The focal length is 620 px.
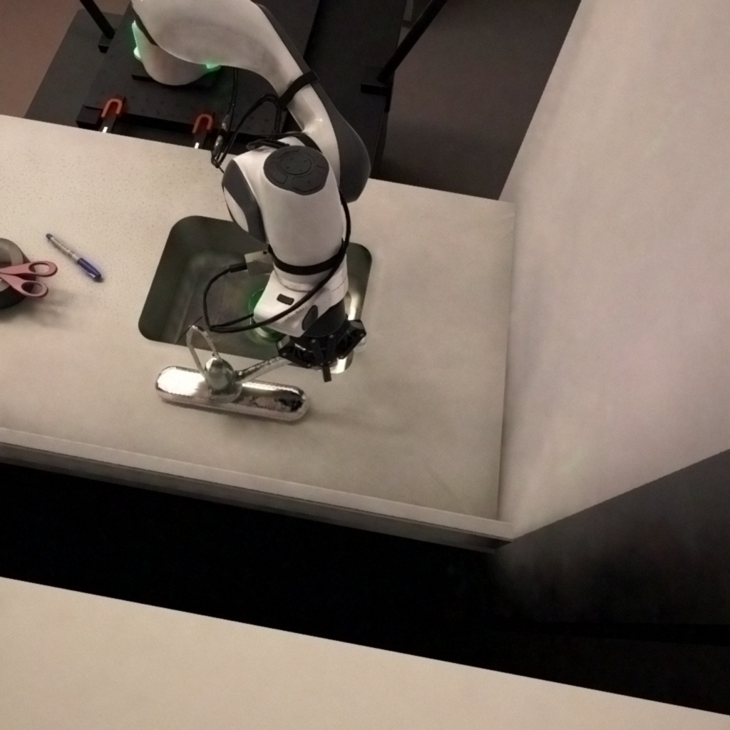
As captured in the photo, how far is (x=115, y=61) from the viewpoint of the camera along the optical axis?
135.0cm

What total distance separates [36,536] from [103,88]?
3.955 feet

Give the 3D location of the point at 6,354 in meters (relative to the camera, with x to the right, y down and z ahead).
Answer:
(-0.598, -0.017, 1.039)

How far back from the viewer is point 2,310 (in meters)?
1.069

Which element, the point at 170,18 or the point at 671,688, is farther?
the point at 671,688

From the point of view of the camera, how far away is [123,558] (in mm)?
1736

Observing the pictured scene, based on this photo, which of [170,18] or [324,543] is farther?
[324,543]

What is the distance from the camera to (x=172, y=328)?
1204 mm

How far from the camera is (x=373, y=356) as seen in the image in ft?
3.506

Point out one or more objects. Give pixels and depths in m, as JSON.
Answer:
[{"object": "tap spout", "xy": [251, 376], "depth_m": 0.974}, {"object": "red handled scissors", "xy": [16, 271], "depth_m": 1.037}]

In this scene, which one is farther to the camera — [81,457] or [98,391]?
[98,391]

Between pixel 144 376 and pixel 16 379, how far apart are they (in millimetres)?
205

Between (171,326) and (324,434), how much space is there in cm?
40.7

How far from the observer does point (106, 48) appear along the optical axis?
1381 millimetres

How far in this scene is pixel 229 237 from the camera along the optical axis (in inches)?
47.44

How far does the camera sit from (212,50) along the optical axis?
737 millimetres

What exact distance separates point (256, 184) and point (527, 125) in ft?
6.563

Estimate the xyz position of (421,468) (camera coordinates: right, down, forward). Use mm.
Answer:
(91, 165, 1000)
